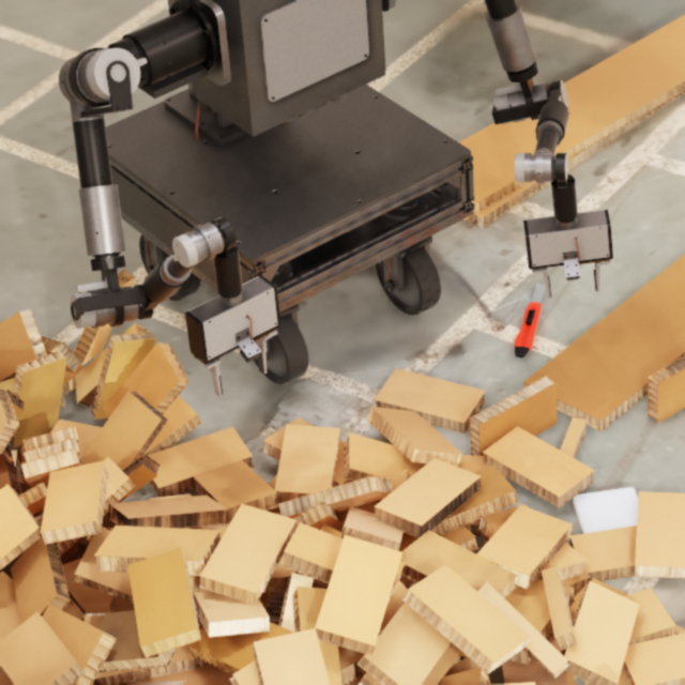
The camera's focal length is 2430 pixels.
distance from camera to the red utility knife at column 530, row 320: 15.1 feet
distance from camera to the brown cardboard block at column 432, row 505: 13.2 feet
distance from camera to the spot at column 78, row 128: 13.5 feet
closer one (the spot at column 663, row 158, the spot at column 81, row 521): the spot at column 81, row 521
